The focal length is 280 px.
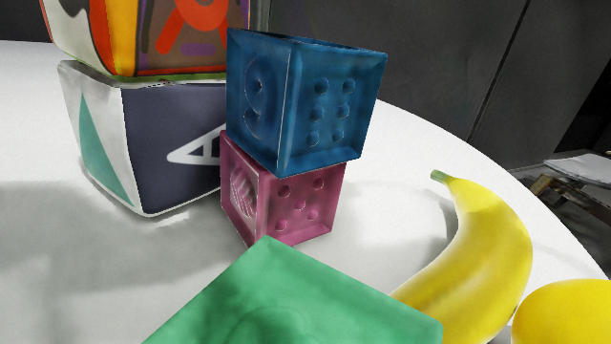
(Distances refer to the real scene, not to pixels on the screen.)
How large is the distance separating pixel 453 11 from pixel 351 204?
1.485 metres

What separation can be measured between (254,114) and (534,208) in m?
0.262

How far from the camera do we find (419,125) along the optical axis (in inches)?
17.55

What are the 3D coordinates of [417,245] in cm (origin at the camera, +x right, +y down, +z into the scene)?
(7.2, 4.7, 17.7)

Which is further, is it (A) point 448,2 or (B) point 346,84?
(A) point 448,2

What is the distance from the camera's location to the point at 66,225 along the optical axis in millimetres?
150

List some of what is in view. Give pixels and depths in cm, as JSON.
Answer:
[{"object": "blue building block", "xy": [320, 86], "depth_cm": 10.9}, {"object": "furniture", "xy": [567, 187], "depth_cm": 145.7}]

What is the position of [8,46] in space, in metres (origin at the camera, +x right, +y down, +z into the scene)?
(-0.580, -0.245, 0.537)

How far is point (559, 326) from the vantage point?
0.090 metres

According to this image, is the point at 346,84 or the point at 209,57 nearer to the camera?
the point at 346,84

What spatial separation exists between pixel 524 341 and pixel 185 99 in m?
0.182

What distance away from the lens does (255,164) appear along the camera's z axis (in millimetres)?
127

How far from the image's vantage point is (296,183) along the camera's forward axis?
0.468 ft

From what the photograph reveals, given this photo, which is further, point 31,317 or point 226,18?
point 226,18

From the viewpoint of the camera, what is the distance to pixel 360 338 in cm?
6.5

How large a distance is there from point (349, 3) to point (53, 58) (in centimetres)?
91.8

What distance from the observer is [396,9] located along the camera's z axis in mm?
1135

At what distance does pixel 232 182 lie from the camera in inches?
6.37
